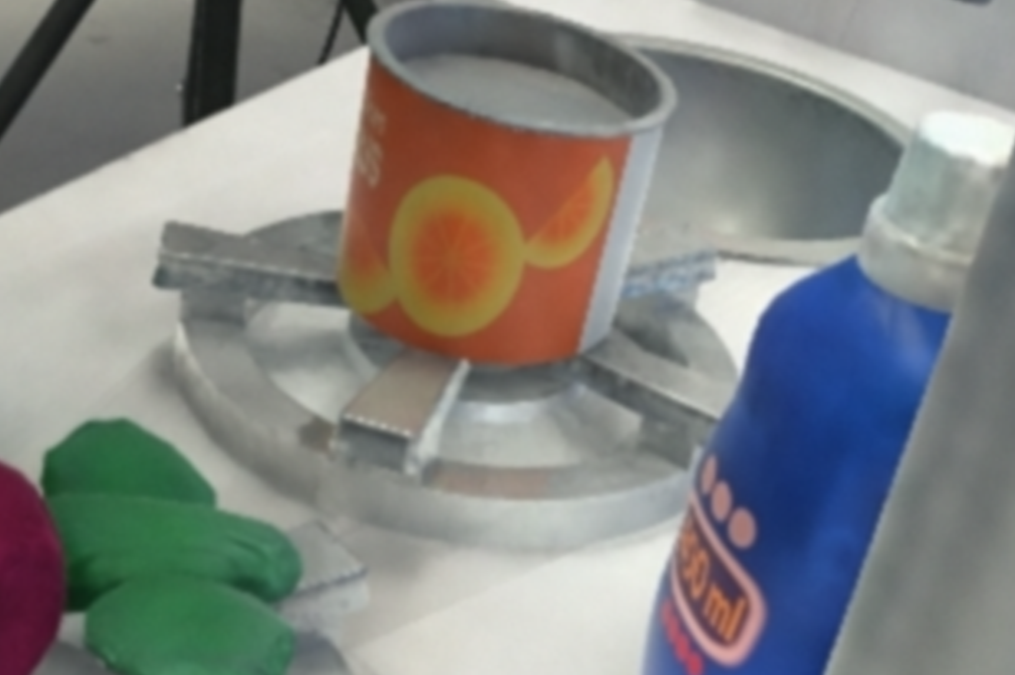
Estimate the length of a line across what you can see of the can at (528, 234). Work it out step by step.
Actual size ≈ 6.1 cm
Edge pixels: (349, 190), (629, 260)
Size in pixels = √((629 - 349)² + (260 - 190)²) = 289 px
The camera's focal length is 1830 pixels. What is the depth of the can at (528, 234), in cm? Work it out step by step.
Distance = focal length · actual size / size in pixels = 1830 · 6.1 / 289 = 38.6 cm
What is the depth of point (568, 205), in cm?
37.1
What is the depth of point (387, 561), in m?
0.37
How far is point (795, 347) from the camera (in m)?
0.28
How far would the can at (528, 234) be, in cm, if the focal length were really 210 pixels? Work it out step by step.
Distance = focal length · actual size / size in pixels = 210 · 6.1 / 289 = 4.4 cm
